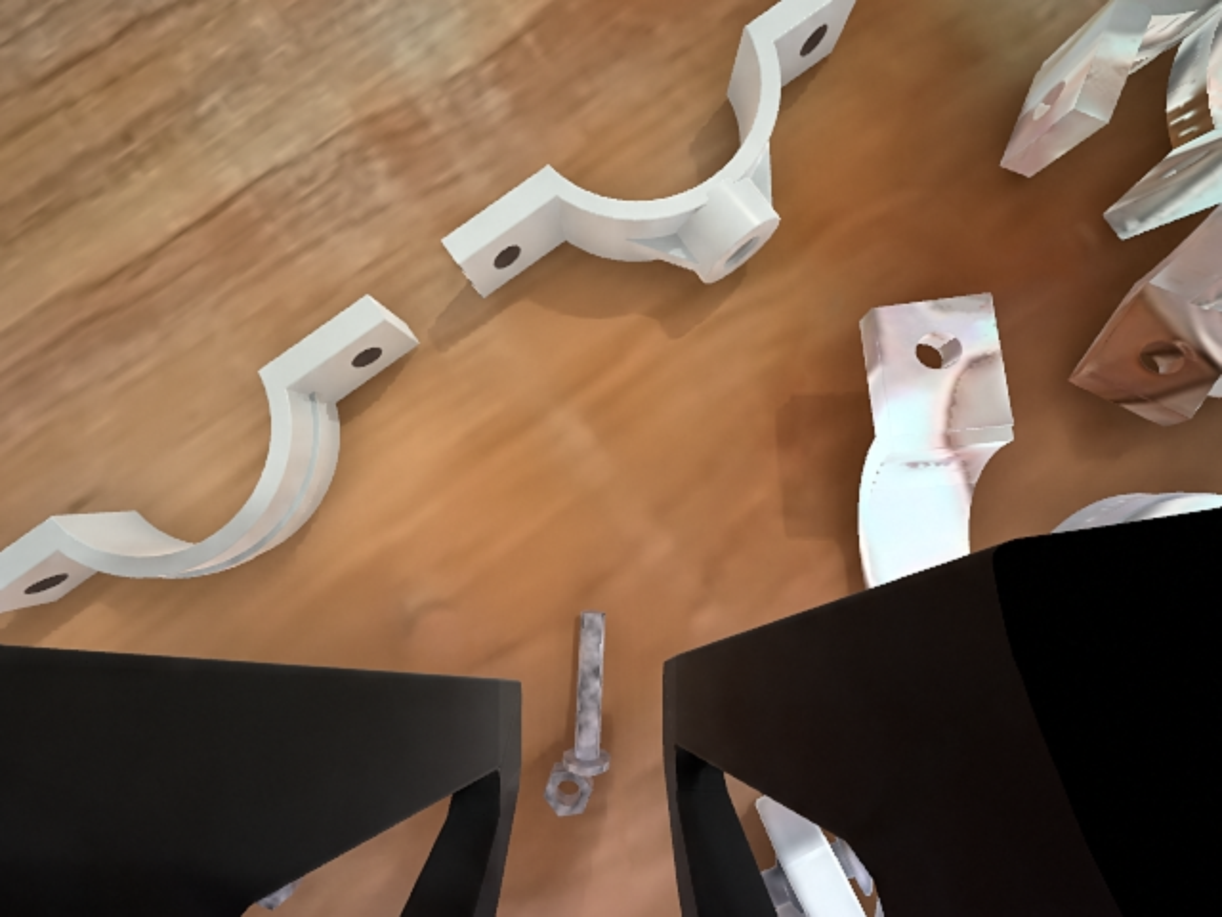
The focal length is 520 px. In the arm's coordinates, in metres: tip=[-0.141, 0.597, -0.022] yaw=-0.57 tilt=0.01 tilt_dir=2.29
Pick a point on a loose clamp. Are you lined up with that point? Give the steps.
Loose clamp: pixel (1066, 88)
Going straight down, the gripper lands at: (596, 678)
Error right in the image ≈ 0.081 m
Error up in the image ≈ 0.104 m
Image right, in the arm's axes = (cos(yaw), sin(yaw)) = (cos(-0.57), sin(-0.57)) = (0.842, -0.540)
Image up, in the arm's axes = (-sin(yaw), cos(yaw)) = (0.540, 0.842)
Move = error right × image right + error up × image up = 0.081 × (0.842, -0.540) + 0.104 × (0.540, 0.842) = (0.124, 0.044) m
Goal = tip + move = (-0.141, 0.597) + (0.124, 0.044) = (-0.017, 0.641) m
Distance to move = √(0.124² + 0.044²) = 0.132 m
Lined up (within 0.02 m)? 0.132 ≥ 0.02, so no
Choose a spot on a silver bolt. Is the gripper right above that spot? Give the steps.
Silver bolt: pixel (589, 747)
Going straight down, the gripper lands at: (596, 678)
Error right in the image ≈ -0.002 m
Error up in the image ≈ -0.012 m
Image right, in the arm's axes = (cos(yaw), sin(yaw)) = (cos(-0.57), sin(-0.57)) = (0.842, -0.540)
Image up, in the arm's axes = (-sin(yaw), cos(yaw)) = (0.540, 0.842)
Move = error right × image right + error up × image up = -0.002 × (0.842, -0.540) + (-0.012) × (0.540, 0.842) = (-0.008, -0.009) m
Goal = tip + move = (-0.141, 0.597) + (-0.008, -0.009) = (-0.149, 0.588) m
Distance to move = √((-0.008)² + (-0.009)²) = 0.012 m
Lined up (within 0.02 m)? 0.012 < 0.02, so yes
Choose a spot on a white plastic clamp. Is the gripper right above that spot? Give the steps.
White plastic clamp: pixel (312, 465)
Going straight down, the gripper lands at: (596, 678)
Error right in the image ≈ -0.050 m
Error up in the image ≈ 0.038 m
Image right, in the arm's axes = (cos(yaw), sin(yaw)) = (cos(-0.57), sin(-0.57)) = (0.842, -0.540)
Image up, in the arm's axes = (-sin(yaw), cos(yaw)) = (0.540, 0.842)
Move = error right × image right + error up × image up = -0.050 × (0.842, -0.540) + 0.038 × (0.540, 0.842) = (-0.022, 0.059) m
Goal = tip + move = (-0.141, 0.597) + (-0.022, 0.059) = (-0.163, 0.656) m
Distance to move = √((-0.022)² + 0.059²) = 0.063 m
Lined up (within 0.02 m)? 0.063 ≥ 0.02, so no
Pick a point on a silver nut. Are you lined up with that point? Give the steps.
Silver nut: pixel (577, 805)
Going straight down, the gripper lands at: (596, 678)
Error right in the image ≈ -0.003 m
Error up in the image ≈ -0.022 m
Image right, in the arm's axes = (cos(yaw), sin(yaw)) = (cos(-0.57), sin(-0.57)) = (0.842, -0.540)
Image up, in the arm's axes = (-sin(yaw), cos(yaw)) = (0.540, 0.842)
Move = error right × image right + error up × image up = -0.003 × (0.842, -0.540) + (-0.022) × (0.540, 0.842) = (-0.014, -0.017) m
Goal = tip + move = (-0.141, 0.597) + (-0.014, -0.017) = (-0.155, 0.580) m
Distance to move = √((-0.014)² + (-0.017)²) = 0.022 m
Lined up (within 0.02 m)? 0.022 ≥ 0.02, so no
